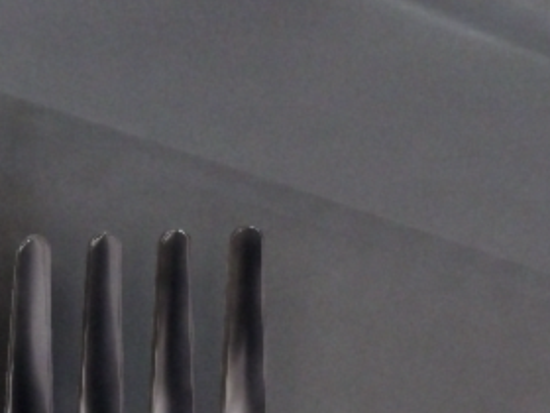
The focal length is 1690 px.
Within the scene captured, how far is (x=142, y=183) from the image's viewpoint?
0.175 meters

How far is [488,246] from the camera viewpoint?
0.625ft

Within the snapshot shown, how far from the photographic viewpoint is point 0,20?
0.135 metres

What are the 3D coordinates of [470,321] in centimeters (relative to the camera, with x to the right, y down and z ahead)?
(2.3, 1.4, 20.1)

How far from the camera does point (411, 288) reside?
19.6 centimetres

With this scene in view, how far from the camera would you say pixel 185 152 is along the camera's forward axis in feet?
0.563

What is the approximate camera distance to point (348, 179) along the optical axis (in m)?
0.171

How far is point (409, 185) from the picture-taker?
168 millimetres

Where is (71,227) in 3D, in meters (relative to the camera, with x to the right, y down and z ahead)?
(-0.021, 0.002, 0.172)

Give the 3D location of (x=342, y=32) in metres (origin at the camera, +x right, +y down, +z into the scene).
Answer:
(0.005, -0.013, 0.123)

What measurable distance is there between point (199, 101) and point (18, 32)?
20mm

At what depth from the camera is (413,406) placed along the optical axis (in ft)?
0.645

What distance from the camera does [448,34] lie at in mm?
119
